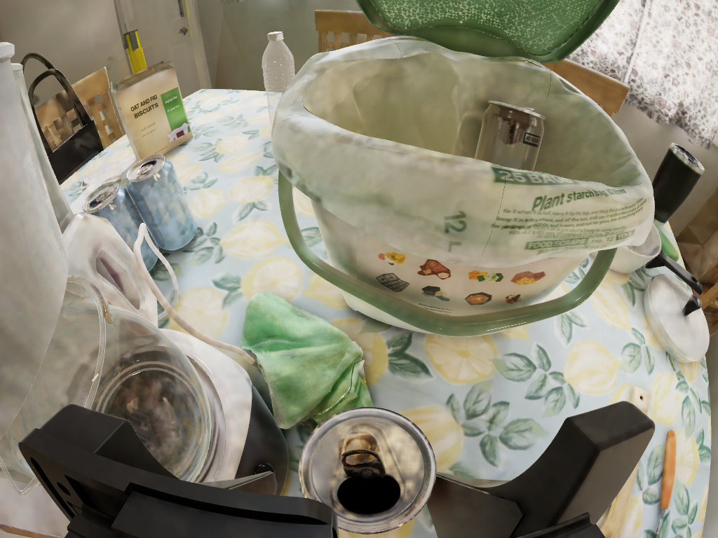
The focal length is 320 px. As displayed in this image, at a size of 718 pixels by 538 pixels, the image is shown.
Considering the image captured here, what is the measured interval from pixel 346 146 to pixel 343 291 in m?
0.179

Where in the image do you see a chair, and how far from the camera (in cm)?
[83,90], 69.6 cm

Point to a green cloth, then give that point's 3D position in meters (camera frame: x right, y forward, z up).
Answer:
(299, 370), at (-0.046, 0.233, -0.078)

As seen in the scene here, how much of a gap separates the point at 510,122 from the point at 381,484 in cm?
26.3

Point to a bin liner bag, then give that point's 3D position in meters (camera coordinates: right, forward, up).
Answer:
(341, 153), at (-0.009, 0.159, 0.061)

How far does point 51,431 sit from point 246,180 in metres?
0.497

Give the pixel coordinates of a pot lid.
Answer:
(676, 307)

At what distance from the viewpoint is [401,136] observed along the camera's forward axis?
305 millimetres

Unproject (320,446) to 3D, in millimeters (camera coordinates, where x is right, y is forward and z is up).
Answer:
(-16, 116, -73)

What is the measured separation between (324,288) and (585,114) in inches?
12.45

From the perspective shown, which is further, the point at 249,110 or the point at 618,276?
the point at 249,110

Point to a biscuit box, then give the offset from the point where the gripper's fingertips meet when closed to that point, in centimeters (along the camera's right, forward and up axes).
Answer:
(155,108), offset (-40.0, 35.3, 42.3)

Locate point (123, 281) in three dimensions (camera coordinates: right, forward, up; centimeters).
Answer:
(-19.4, 21.2, -1.1)

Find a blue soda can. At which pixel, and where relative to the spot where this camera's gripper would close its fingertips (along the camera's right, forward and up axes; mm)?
[159, 179], offset (-224, 172, 206)

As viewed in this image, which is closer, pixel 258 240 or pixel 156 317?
pixel 156 317

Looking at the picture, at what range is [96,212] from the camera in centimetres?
26.4

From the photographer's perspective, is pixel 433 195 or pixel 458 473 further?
pixel 458 473

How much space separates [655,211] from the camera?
42.9 centimetres

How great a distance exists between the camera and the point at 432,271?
0.723 ft

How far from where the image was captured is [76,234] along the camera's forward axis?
143 millimetres

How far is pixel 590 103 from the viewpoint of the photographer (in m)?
0.197

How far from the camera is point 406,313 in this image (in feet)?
0.753

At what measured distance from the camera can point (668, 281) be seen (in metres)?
0.330
